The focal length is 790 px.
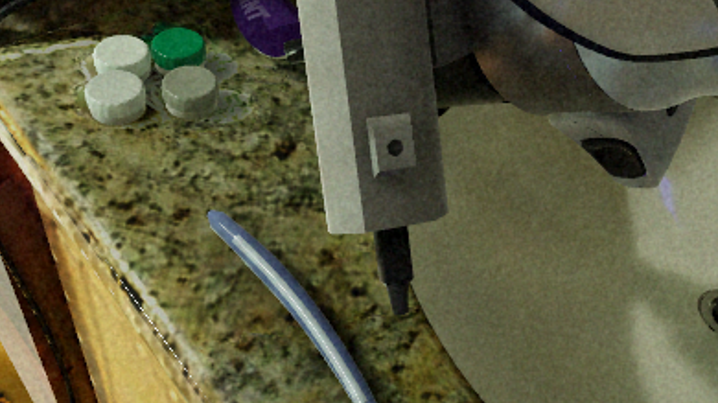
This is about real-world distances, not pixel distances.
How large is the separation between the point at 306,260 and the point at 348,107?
0.512 ft

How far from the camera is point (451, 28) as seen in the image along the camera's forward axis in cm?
28.1

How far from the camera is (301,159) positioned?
44.9cm

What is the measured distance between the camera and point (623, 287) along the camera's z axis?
60.7 centimetres

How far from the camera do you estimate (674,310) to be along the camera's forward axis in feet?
1.971

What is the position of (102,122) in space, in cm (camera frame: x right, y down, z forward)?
(-14.5, -4.5, 45.2)

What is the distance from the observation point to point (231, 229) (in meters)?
0.396

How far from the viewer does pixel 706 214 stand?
2.026 ft

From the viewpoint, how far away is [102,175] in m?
0.428

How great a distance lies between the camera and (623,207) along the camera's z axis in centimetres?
63.3

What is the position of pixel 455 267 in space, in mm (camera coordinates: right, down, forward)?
(69, 47, 560)

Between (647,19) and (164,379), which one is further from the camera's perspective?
(164,379)

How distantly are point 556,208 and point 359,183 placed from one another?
1.299ft

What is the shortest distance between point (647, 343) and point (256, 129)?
329mm

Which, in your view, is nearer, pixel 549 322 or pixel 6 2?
pixel 6 2

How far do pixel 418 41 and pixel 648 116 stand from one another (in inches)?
3.84

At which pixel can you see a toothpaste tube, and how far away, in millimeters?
(278, 23), 479 millimeters

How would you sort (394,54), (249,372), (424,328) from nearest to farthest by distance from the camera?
(394,54), (249,372), (424,328)
